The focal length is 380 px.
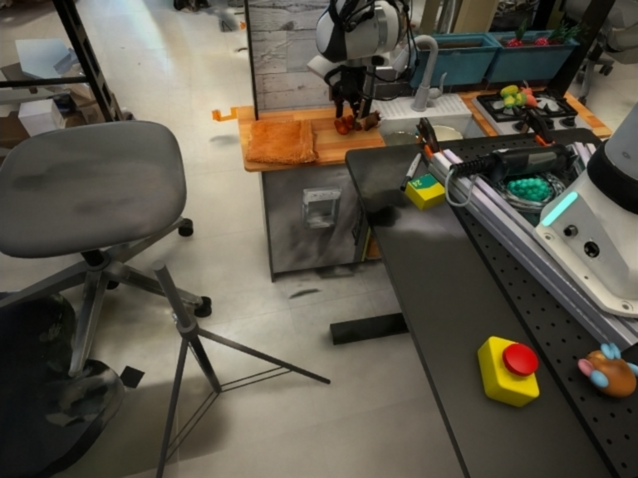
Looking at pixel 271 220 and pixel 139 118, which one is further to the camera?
pixel 139 118

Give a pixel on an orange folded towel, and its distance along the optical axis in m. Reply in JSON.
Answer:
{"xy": [283, 150], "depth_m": 1.012}

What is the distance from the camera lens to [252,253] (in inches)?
60.18

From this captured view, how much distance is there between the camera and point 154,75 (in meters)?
2.365

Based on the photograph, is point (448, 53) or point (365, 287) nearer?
point (448, 53)

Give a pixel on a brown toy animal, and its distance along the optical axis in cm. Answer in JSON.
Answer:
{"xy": [611, 381], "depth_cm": 47.3}

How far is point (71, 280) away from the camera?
4.077 feet

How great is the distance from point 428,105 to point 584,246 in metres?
0.800

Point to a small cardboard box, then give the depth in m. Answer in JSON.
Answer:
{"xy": [433, 195], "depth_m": 0.700}

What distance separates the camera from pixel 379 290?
4.738ft

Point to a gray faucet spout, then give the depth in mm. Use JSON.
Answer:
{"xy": [428, 69], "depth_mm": 1100}

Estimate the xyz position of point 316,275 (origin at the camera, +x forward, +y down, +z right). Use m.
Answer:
(1.474, 0.142, -0.011)

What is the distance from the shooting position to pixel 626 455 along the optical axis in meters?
0.454

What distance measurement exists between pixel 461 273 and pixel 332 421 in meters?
0.739

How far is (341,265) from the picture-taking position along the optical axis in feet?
4.952

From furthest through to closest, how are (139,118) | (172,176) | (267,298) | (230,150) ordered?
(139,118), (230,150), (267,298), (172,176)

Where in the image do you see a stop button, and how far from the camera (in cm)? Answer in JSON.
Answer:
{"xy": [503, 363], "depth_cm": 48.5}

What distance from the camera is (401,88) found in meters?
1.216

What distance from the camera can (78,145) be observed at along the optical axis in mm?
1107

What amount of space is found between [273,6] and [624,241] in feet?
2.904

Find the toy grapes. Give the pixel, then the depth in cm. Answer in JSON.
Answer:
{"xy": [528, 192], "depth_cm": 69.5}

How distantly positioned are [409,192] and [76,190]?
0.845 meters

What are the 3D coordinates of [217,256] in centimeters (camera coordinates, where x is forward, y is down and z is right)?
(151.3, 6.7, -40.3)
